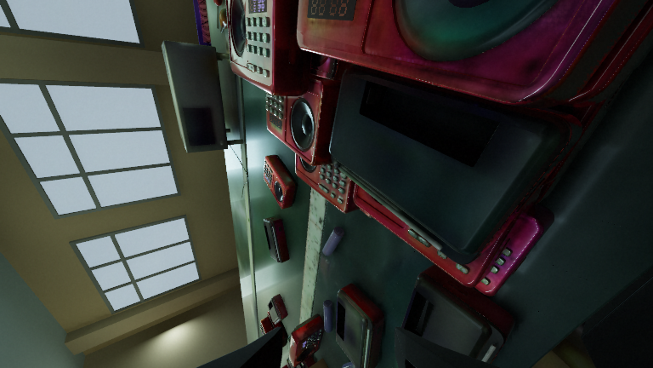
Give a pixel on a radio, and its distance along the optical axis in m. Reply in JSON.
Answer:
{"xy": [311, 330], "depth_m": 0.448}

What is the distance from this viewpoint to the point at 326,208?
0.37m

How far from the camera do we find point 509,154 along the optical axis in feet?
0.25

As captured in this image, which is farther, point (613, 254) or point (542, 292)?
point (542, 292)

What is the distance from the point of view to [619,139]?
4.59 inches

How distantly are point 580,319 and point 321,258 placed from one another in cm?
33.7

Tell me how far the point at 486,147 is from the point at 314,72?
0.13m

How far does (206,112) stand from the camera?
611 mm

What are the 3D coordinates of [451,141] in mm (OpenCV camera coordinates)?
(60, -20, 106)

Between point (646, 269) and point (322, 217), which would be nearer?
point (646, 269)

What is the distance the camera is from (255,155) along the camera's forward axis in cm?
65.6

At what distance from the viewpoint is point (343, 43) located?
3.48 inches

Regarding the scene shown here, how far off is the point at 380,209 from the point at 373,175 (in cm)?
6.1

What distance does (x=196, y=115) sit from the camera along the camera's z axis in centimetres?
60.2

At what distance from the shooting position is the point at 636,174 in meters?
0.11

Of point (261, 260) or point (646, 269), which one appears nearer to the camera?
point (646, 269)

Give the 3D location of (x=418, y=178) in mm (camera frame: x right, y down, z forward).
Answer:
(45, -3, 107)

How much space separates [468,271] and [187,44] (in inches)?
27.75
